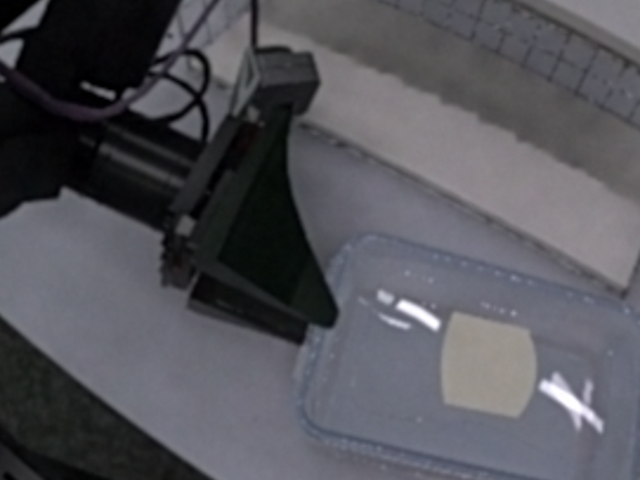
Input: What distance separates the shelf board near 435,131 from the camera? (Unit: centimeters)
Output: about 44.8 cm
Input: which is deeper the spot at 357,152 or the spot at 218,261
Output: the spot at 357,152
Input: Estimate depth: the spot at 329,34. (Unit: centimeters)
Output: about 50.1 cm
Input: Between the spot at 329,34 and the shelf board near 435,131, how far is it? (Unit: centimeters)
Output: about 13.6 cm
